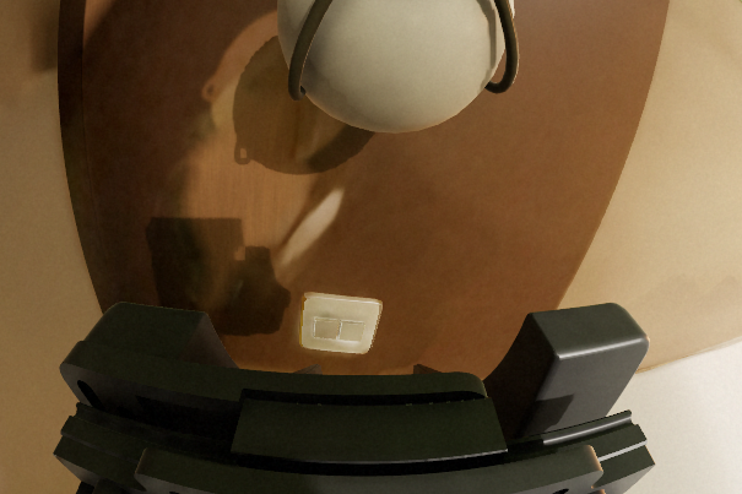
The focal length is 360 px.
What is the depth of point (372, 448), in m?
0.031
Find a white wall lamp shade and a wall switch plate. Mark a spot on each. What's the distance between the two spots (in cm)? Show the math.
White wall lamp shade: at (391, 17), depth ≈ 10.3 cm
Wall switch plate: at (363, 309), depth ≈ 36.9 cm
Gap across the image ≈ 17.1 cm
Depth gap = 36.9 - 10.3 = 26.6 cm
Straight-line distance = √(gap across the image² + depth gap²) = √(17.1² + 26.6²) = 31.6 cm
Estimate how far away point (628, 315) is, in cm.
4.8
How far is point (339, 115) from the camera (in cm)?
16.1
